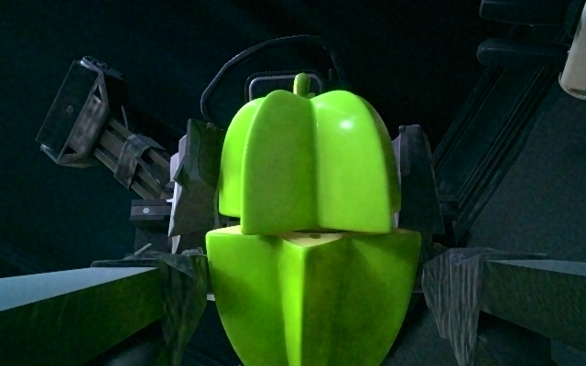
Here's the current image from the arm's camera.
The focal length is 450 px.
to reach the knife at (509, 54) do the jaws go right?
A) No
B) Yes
B
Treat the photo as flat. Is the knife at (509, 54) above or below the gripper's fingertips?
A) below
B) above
B
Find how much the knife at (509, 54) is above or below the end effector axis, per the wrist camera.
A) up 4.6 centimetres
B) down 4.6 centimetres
A
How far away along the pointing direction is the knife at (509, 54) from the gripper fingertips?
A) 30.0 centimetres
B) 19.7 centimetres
B
